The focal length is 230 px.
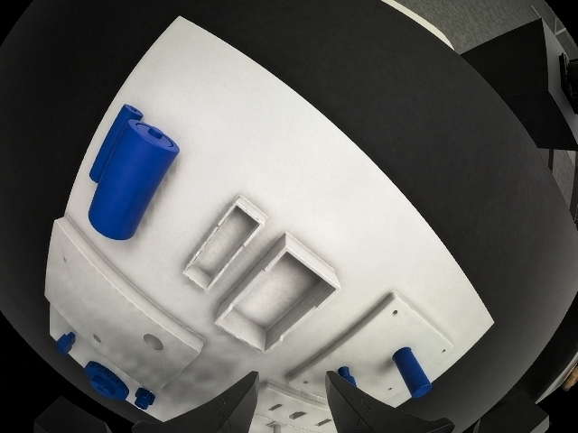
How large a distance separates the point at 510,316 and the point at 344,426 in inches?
10.51

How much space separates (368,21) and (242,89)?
0.10 meters

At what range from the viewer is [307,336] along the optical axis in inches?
5.81

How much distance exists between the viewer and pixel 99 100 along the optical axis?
0.361ft

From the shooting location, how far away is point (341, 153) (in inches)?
4.69

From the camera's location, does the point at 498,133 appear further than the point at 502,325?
No

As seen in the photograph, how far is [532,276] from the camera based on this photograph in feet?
0.52

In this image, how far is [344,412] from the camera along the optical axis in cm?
7.3

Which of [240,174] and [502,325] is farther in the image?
[502,325]

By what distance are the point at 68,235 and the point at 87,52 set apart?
0.14 metres

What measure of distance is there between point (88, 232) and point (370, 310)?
21.2 centimetres

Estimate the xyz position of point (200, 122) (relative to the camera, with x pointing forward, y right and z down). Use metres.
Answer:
(0.113, -0.048, -0.052)

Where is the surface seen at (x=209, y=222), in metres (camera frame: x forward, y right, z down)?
(0.126, -0.046, 0.003)

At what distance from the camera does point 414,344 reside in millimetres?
145

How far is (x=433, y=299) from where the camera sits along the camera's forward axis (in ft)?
0.48

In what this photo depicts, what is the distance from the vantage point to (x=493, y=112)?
117 mm

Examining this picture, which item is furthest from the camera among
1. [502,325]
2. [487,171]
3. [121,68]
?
[502,325]

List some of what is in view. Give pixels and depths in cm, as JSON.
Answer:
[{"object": "large blue cylinder", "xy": [122, 187], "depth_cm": 8.9}, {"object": "large blue peg", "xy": [420, 382], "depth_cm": 11.0}]
